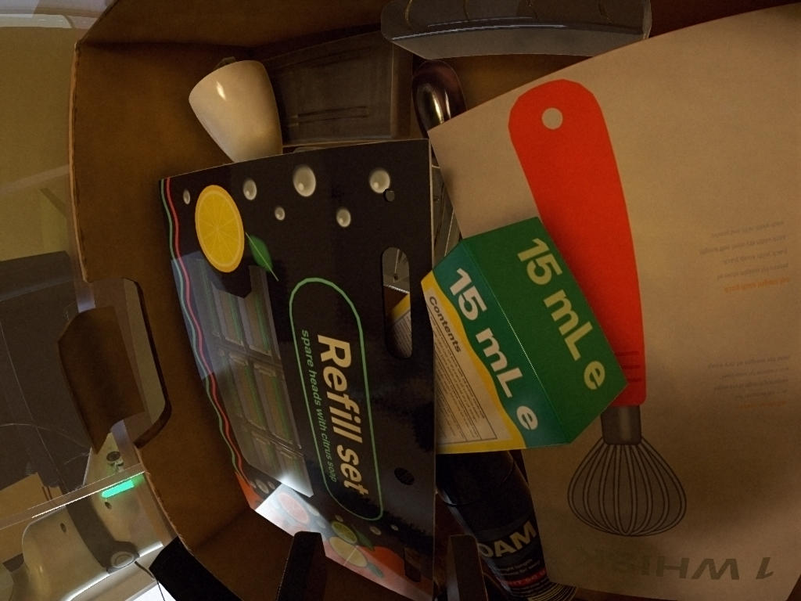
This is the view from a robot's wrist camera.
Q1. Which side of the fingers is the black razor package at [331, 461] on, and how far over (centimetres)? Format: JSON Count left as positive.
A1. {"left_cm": 2.2}

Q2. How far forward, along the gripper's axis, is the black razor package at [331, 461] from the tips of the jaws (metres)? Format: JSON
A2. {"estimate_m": 0.041}

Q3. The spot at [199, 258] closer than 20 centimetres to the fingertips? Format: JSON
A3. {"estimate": true}

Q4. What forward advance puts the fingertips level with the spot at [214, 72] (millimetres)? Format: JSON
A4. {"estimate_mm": 69}

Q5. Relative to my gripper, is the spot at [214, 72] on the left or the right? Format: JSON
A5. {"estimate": "left"}

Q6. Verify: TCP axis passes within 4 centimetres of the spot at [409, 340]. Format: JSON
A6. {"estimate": false}

